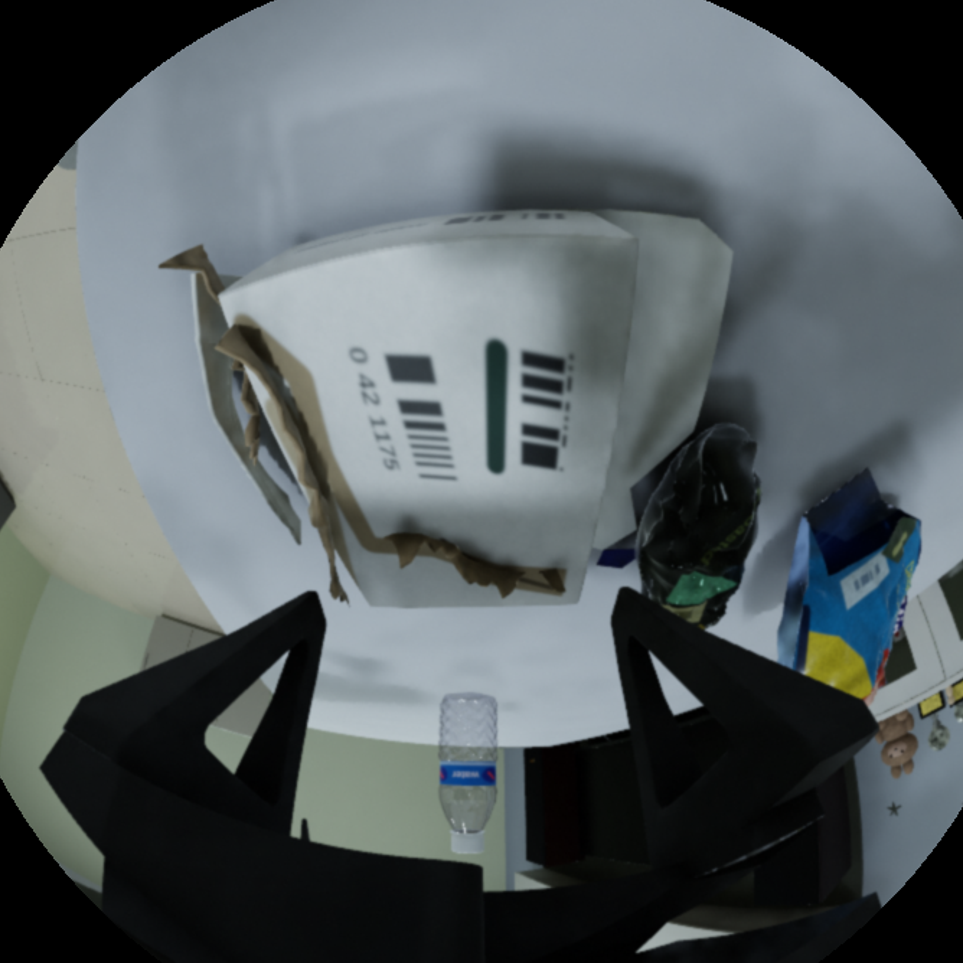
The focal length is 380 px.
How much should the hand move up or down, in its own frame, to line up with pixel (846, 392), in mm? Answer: up: 71
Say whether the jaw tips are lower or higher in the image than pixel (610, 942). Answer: higher
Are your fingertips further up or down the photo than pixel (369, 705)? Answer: up
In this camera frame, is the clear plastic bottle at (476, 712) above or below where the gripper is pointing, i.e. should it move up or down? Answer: down
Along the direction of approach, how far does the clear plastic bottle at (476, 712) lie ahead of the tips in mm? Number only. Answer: 118
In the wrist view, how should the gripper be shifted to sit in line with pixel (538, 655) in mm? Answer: right: 43 / down: 136
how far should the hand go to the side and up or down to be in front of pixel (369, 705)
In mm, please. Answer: left: 149 / down: 365
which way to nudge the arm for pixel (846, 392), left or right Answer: right
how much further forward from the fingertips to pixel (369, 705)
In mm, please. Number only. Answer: 193
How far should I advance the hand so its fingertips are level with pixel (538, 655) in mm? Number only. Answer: 95
